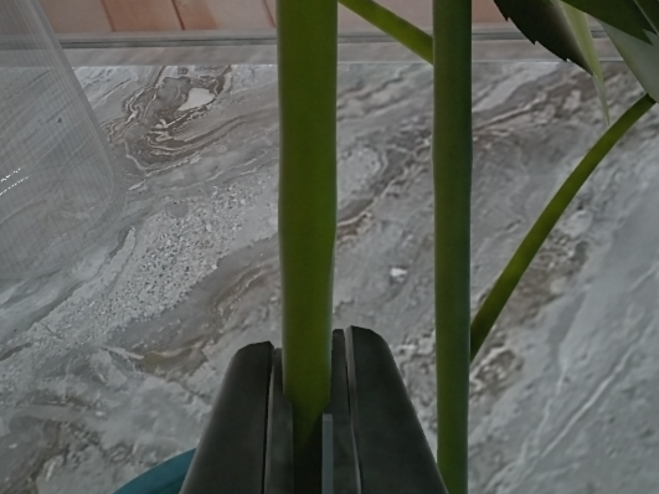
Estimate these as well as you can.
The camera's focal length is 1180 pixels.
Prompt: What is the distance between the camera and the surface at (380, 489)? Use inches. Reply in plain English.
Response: Approximately 3.1 inches.

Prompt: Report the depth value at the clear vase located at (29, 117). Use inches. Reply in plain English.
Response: 20.1 inches.

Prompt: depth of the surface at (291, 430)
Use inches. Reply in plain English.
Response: Approximately 3.4 inches.

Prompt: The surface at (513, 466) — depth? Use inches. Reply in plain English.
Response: 16.7 inches, roughly.

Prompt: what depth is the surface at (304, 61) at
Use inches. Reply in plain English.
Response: It's about 2.7 inches away.

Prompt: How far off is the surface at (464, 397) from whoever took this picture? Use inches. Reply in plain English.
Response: 5.5 inches, roughly.

